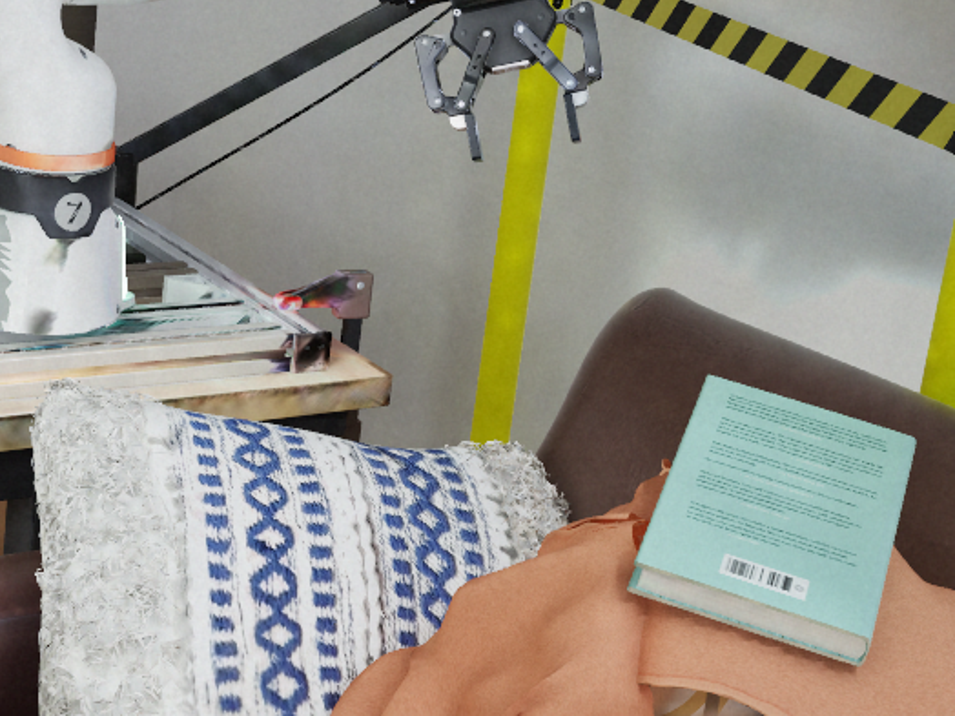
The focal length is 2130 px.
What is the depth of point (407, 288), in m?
3.644
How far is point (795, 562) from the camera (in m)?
1.417
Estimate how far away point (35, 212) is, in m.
1.828
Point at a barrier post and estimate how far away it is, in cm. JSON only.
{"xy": [544, 88], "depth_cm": 317.0}
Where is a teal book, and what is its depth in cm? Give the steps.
Position in the image: (822, 531)
Opposite edges: (665, 480), (890, 553)
Size in pixels = sqrt((890 - 665)**2 + (553 - 480)**2) = 237 px
Actual size ~ 15.8 cm
Depth = focal length * actual size / size in pixels = 2130 * 15.8 / 237 = 142.0 cm
